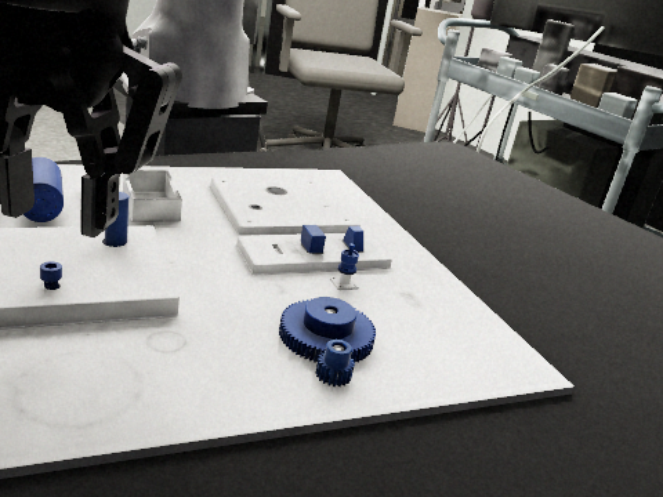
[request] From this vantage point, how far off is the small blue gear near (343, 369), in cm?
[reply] 37.9
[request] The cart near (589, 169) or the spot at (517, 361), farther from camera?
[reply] cart near (589, 169)
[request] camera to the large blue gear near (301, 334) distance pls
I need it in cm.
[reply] 40.5
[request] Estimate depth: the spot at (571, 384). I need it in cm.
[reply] 42.5
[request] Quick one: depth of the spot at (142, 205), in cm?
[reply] 52.6
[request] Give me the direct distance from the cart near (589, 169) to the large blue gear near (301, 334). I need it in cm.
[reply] 139.9
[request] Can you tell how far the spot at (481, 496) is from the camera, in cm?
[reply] 33.2
